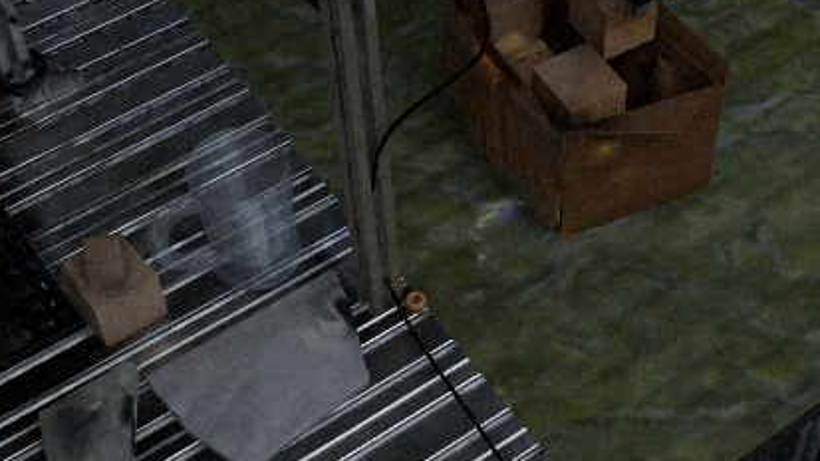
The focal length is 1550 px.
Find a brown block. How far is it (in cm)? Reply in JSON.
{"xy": [106, 285], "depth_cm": 129.2}
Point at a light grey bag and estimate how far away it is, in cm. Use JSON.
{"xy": [235, 412], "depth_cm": 127.8}
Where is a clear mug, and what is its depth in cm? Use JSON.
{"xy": [245, 175], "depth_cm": 136.0}
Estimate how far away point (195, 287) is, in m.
1.370
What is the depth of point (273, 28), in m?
1.564
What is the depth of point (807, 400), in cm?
132.1
